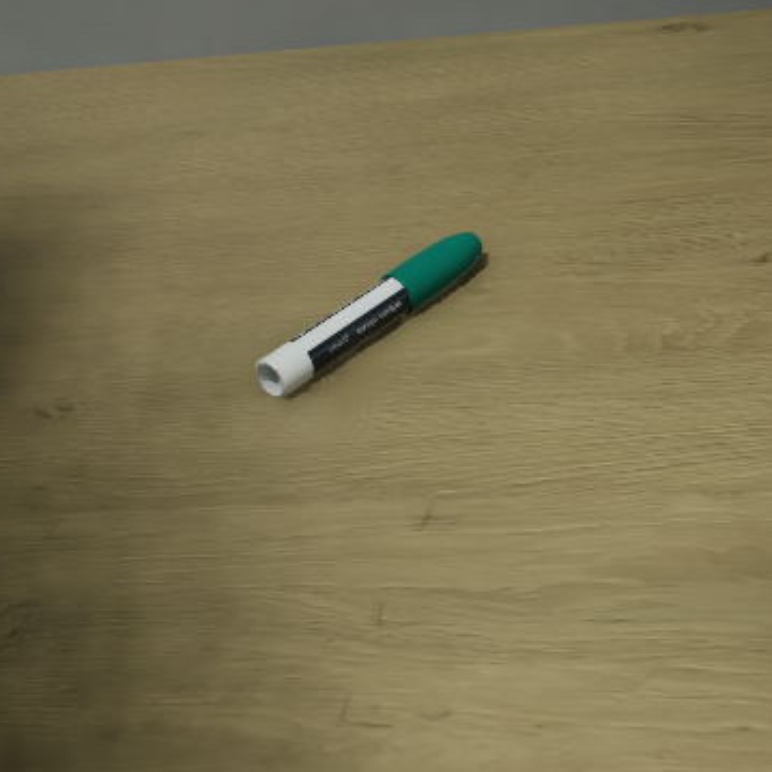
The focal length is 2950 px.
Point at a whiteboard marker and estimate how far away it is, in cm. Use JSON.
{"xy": [355, 330], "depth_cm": 123.8}
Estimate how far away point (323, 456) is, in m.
1.18
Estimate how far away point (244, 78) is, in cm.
152.4
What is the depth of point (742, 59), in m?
1.42
